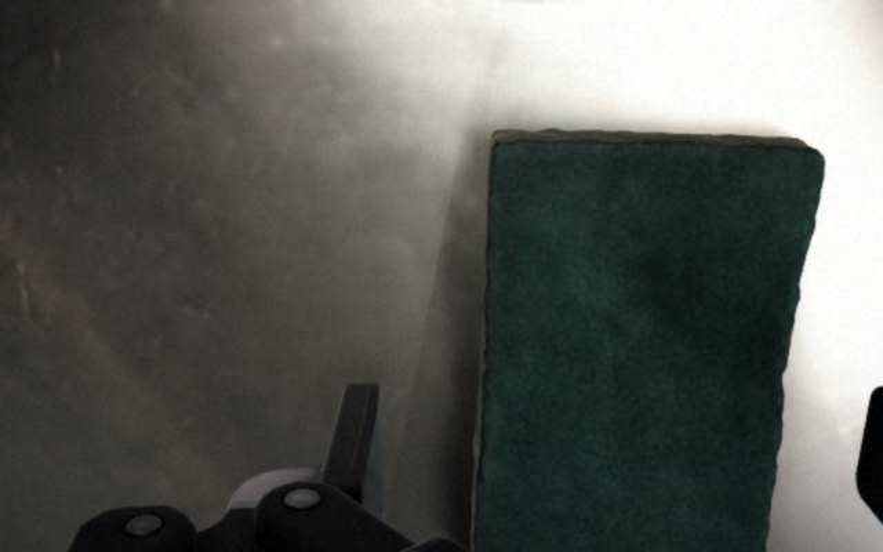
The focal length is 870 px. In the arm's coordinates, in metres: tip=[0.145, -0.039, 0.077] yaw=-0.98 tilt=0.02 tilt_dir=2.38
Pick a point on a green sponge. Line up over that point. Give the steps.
Green sponge: pixel (656, 345)
Spot straight below the gripper: (585, 341)
Offset right in the picture: about 0.017 m
Offset up in the picture: about 0.000 m
Picture right, in the arm's axes = (cos(yaw), sin(yaw)) = (cos(-0.98), sin(-0.98)) = (0.557, -0.830)
Picture up, in the arm's axes = (-sin(yaw), cos(yaw)) = (0.830, 0.557)
Move = offset right * picture right + offset up * picture up = 0.017 * (0.557, -0.830) + 0.000 * (0.830, 0.557) = (0.009, -0.014) m
Target = tip + move = (0.145, -0.039) + (0.009, -0.014) = (0.154, -0.053) m
Length of the move = sqrt(0.009^2 + (-0.014)^2) = 0.017 m
Lined up already (within 0.02 m)? 0.017 < 0.02, so yes
